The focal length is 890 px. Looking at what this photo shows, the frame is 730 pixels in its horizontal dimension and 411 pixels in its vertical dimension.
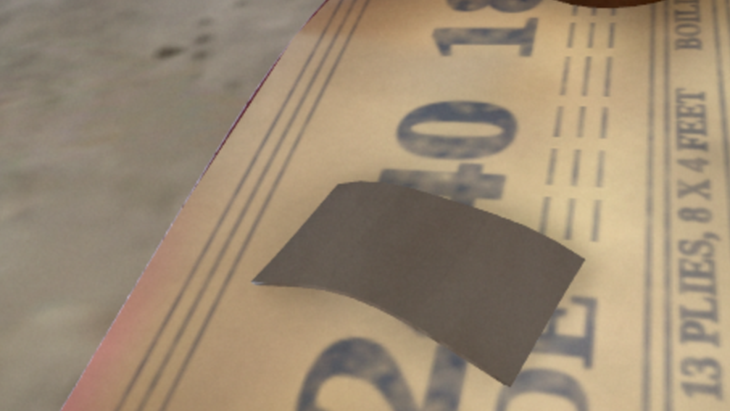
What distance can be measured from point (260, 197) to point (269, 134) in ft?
0.095

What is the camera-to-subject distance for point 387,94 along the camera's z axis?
26.8cm

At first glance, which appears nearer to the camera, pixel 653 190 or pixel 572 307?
pixel 572 307

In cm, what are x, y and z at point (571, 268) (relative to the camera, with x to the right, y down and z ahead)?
(4.6, 1.4, 19.9)

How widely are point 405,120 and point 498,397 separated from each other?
100 mm

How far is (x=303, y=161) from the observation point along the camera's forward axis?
0.813 feet

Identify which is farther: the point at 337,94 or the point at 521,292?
the point at 337,94

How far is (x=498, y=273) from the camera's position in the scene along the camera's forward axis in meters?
0.197

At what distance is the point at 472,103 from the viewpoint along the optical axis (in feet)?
0.846

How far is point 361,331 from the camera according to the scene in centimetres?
19.7

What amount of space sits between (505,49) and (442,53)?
0.064 feet

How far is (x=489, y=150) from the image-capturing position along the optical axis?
0.240 metres

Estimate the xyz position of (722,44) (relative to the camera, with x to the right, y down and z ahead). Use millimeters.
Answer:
(105, -47, 264)

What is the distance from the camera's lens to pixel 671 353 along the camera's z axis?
0.182 metres

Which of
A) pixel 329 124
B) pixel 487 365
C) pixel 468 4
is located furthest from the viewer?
pixel 468 4

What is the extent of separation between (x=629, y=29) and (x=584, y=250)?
0.329ft

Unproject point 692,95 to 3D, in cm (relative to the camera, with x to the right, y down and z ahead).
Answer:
(8.9, -3.0, 24.6)

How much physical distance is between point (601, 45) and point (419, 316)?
12.6 cm

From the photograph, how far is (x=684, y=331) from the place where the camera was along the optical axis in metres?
0.186

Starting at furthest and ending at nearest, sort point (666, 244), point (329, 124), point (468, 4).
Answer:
point (468, 4) > point (329, 124) > point (666, 244)

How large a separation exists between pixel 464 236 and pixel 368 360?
37mm

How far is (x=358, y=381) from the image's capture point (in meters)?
0.187
